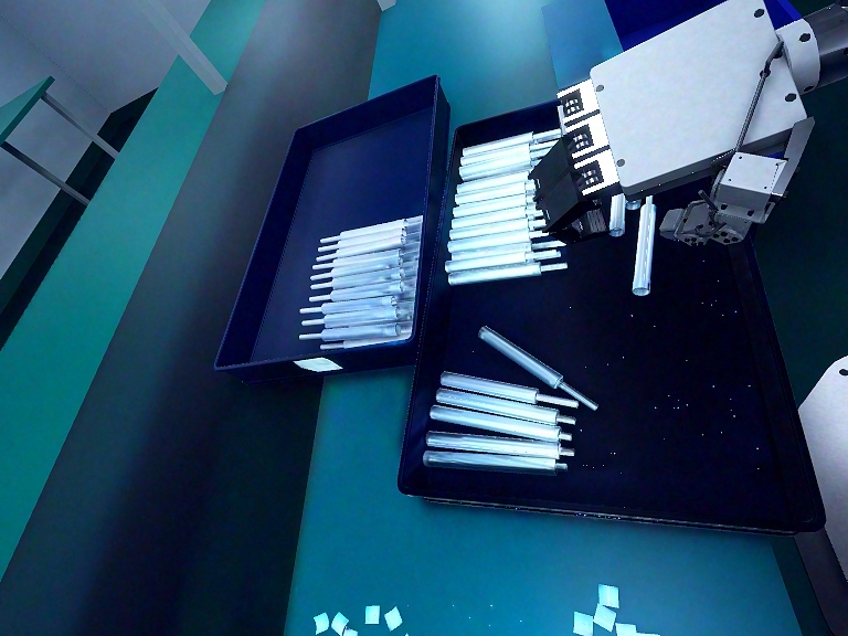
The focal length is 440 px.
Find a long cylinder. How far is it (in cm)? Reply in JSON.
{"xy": [531, 444], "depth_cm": 42.1}
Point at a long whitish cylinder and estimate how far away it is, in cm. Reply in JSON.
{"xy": [466, 381], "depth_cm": 48.3}
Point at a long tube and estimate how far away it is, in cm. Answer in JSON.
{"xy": [644, 255], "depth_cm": 47.1}
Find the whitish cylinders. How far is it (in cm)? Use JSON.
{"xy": [381, 254], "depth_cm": 60.3}
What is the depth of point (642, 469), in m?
0.39
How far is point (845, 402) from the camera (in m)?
0.71
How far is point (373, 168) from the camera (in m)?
0.79
